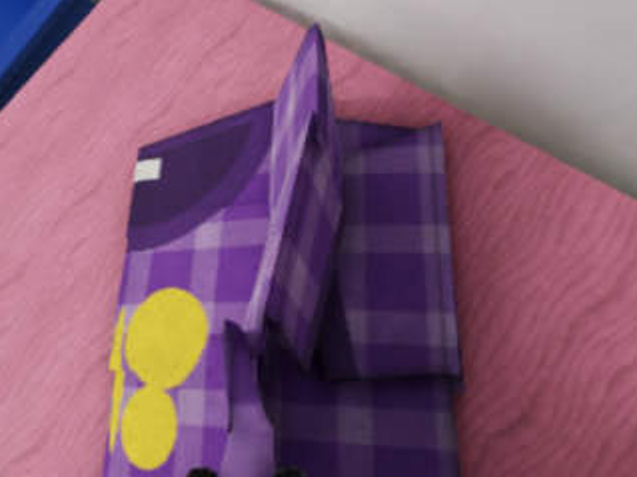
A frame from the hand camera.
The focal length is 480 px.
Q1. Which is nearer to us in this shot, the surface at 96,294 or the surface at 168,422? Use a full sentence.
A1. The nearer to the camera, of the surface at 96,294 and the surface at 168,422, is the surface at 168,422.

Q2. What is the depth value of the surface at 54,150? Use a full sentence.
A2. In camera coordinates, the surface at 54,150 has a depth of 284 millimeters.

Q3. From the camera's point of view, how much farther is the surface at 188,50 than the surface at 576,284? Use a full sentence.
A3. The front-to-back separation from the surface at 576,284 back to the surface at 188,50 is 60 millimeters.

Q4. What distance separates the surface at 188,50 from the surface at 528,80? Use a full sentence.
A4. The vector from the surface at 188,50 to the surface at 528,80 has a length of 194 millimeters.

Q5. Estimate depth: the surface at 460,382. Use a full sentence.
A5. The image puts the surface at 460,382 at a depth of 221 millimeters.

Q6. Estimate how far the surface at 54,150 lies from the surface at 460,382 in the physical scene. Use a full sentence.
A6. The surface at 54,150 lies at a distance from the surface at 460,382 of about 261 millimeters.

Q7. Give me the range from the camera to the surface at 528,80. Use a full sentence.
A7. The surface at 528,80 lies at roughly 247 millimeters from the camera.

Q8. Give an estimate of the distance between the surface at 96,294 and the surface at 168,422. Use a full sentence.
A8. Measured point to point, the surface at 96,294 and the surface at 168,422 are 84 millimeters apart.

